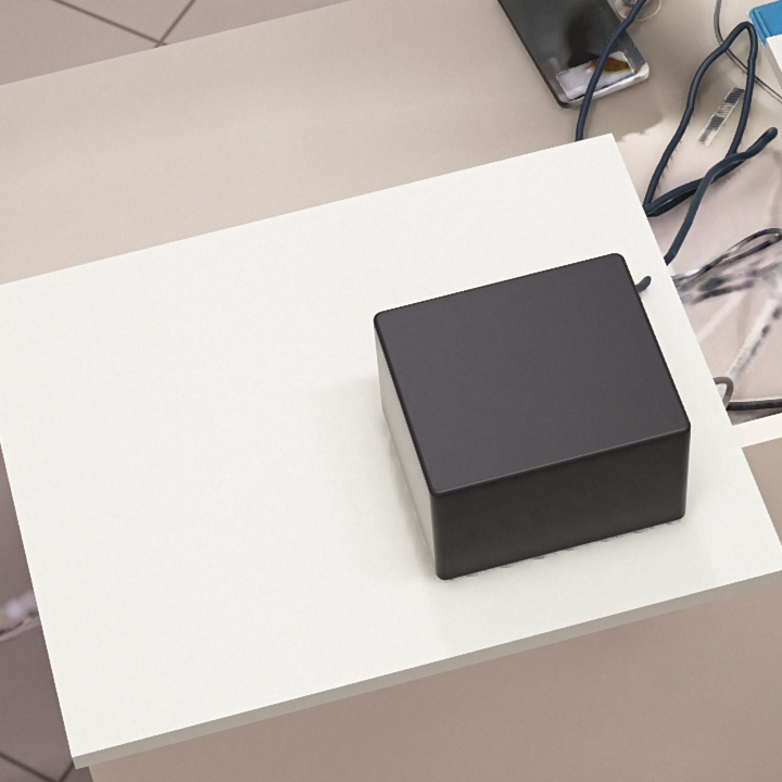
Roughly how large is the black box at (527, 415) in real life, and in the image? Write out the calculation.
Actual size ≈ 16.5 cm
Edges: (395, 450), (672, 378)
Size in pixels = √((672 − 395)² + (450 − 378)²) = 286 px
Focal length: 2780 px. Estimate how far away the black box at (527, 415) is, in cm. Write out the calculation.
Depth = focal length × actual size ÷ size in pixels = 2780 × 16.5 ÷ 286 = 160.4 cm
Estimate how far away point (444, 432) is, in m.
1.536
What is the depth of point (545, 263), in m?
1.715
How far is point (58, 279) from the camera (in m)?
1.734
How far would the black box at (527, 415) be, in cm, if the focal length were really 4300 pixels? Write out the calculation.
Depth = focal length × actual size ÷ size in pixels = 4300 × 16.5 ÷ 286 = 248.1 cm
